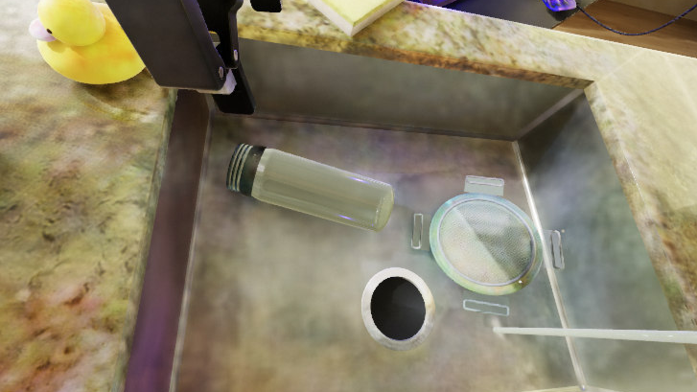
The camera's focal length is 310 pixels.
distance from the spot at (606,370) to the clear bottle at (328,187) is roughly 43 centimeters
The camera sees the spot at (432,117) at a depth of 50 centimeters.
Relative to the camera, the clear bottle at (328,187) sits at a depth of 38 centimeters.
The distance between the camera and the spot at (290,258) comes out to 40 centimeters.
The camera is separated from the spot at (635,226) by 38 centimeters.
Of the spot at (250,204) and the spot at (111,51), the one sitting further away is the spot at (250,204).
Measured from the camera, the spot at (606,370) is 41 centimeters away.
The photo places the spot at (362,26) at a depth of 36 centimeters.
